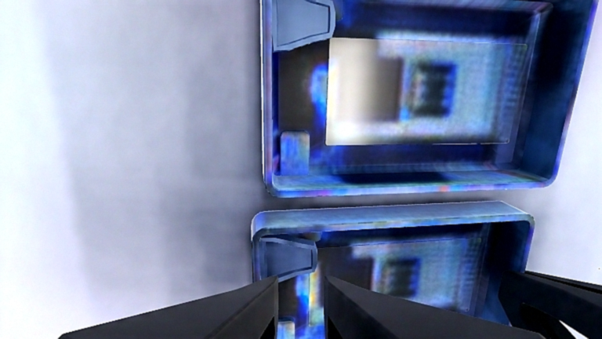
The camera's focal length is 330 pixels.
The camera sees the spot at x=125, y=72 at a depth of 11.1cm.
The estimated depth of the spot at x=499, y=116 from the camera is 13.3cm.
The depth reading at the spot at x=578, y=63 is 11.4cm.
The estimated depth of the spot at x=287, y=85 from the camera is 11.8cm.
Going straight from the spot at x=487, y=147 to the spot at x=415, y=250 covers 5.3cm.
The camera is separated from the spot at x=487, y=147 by 13.7cm.
